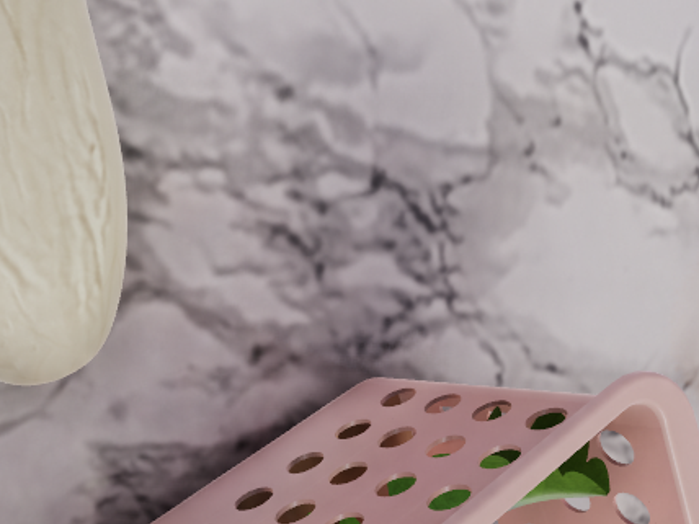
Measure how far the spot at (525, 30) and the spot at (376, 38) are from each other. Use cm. ~5.6 centimetres
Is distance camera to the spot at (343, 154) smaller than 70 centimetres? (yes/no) Yes
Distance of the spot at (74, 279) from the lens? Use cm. ~19.4 centimetres
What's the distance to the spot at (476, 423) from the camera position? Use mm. ~237 millimetres
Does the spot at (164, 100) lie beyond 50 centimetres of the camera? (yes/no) No
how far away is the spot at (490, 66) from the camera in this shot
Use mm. ~309 millimetres
